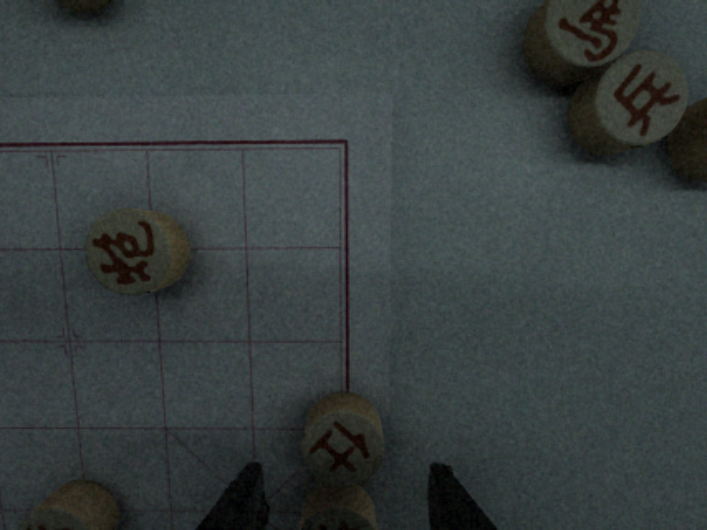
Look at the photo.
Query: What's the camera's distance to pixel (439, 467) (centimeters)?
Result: 8.4 cm
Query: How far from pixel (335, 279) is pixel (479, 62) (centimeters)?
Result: 7.9 cm
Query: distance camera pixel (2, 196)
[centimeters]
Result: 10.1 cm
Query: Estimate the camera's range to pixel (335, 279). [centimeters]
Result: 10.6 cm
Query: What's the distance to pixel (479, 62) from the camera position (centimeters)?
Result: 10.2 cm
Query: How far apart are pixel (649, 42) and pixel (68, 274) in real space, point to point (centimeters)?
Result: 19.3 cm
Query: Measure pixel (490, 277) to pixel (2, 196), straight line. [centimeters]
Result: 15.8 cm
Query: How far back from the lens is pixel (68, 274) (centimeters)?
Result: 10.4 cm
